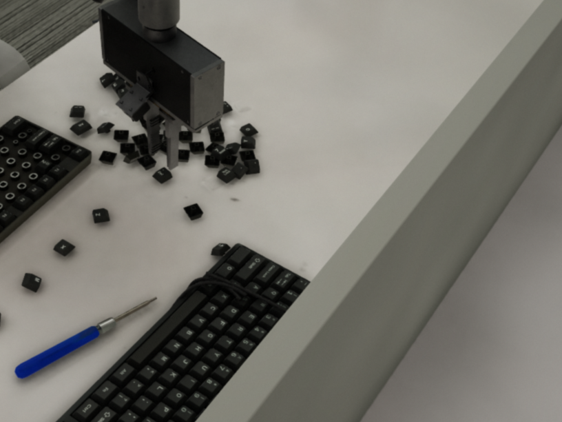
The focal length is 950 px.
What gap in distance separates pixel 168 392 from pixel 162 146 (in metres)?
0.367

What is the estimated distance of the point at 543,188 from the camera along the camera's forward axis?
1200 mm

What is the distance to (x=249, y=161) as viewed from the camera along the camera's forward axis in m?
1.177

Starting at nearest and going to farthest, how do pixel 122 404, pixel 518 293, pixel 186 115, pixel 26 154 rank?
pixel 122 404 → pixel 186 115 → pixel 518 293 → pixel 26 154

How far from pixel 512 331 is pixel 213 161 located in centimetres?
41.3

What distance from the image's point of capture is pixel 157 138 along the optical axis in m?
1.130

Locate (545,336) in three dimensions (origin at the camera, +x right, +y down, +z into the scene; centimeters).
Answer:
(28.7, 13.7, 103.8)

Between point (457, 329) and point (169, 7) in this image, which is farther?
point (457, 329)

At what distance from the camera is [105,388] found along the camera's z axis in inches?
36.75

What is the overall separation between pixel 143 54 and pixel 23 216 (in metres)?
0.245

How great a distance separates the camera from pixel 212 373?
0.954m

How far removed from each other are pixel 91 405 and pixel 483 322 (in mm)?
432

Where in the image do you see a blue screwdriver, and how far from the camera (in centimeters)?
(81,340), 97.7 centimeters

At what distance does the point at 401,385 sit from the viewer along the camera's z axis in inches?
38.62

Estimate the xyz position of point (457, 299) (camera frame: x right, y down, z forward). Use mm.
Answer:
(198, 99, 1065)

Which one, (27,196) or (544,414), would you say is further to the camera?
(27,196)

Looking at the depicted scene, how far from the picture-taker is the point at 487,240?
44.51 inches

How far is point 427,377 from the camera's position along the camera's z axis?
99.0 centimetres
